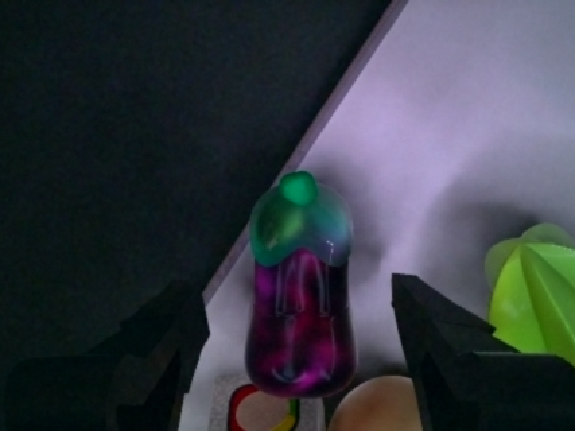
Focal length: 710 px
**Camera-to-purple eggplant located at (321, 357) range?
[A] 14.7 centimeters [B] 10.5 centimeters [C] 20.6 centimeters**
[C]

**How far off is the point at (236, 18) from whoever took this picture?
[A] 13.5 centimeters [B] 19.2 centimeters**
[B]

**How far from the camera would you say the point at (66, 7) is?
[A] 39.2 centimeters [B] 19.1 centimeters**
[B]

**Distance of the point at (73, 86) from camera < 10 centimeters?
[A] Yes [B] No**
[B]

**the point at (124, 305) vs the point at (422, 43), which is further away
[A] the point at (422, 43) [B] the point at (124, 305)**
[B]

